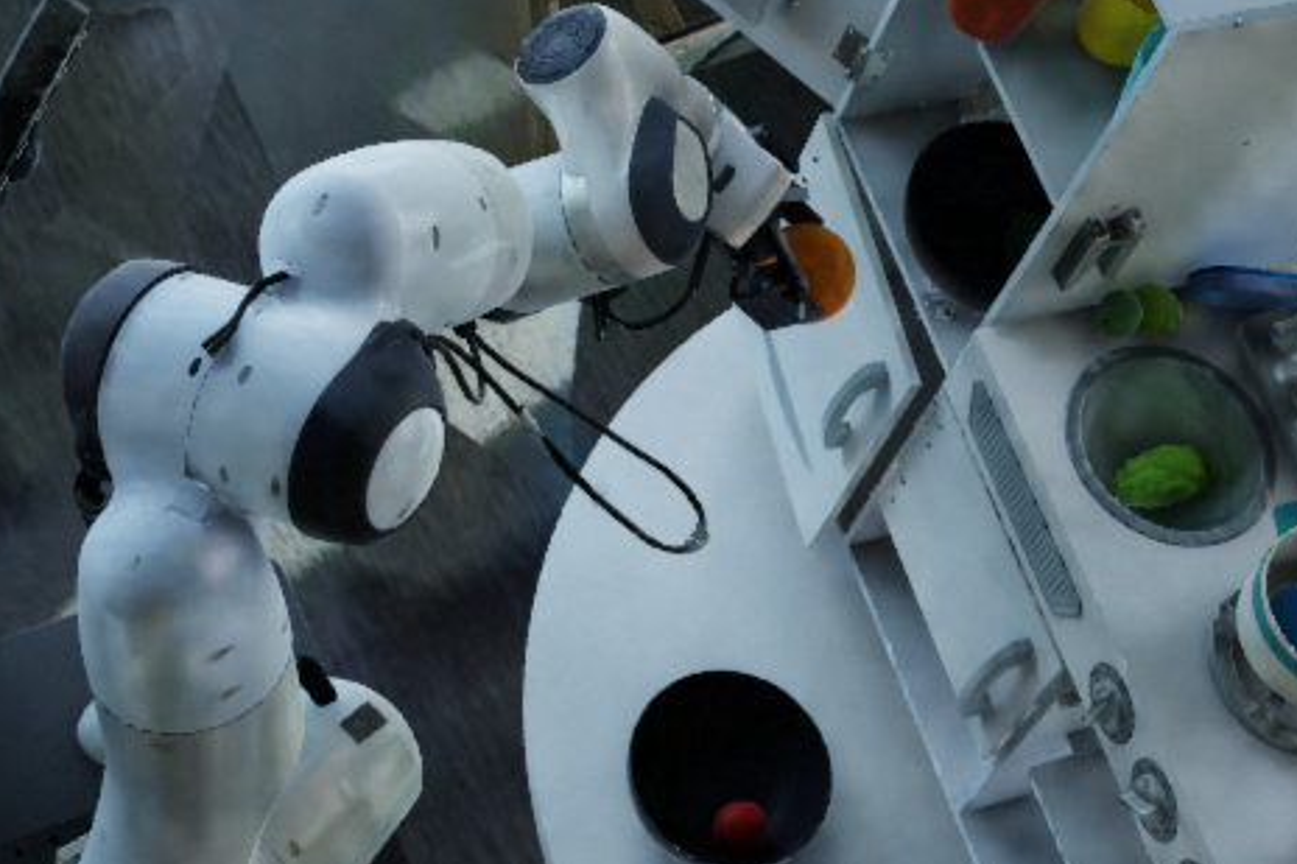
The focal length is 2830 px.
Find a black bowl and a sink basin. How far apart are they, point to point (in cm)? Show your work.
Black bowl: pixel (694, 725), depth: about 235.3 cm
Sink basin: pixel (1225, 420), depth: about 214.4 cm
Gap in the image plane: about 48.9 cm
Depth gap = 235.3 - 214.4 = 20.9 cm
Distance = sqrt(gap in the image plane^2 + depth gap^2) = sqrt(48.9^2 + 20.9^2) = 53.2 cm
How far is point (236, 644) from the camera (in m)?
1.479
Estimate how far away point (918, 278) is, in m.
2.226
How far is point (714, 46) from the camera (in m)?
3.500
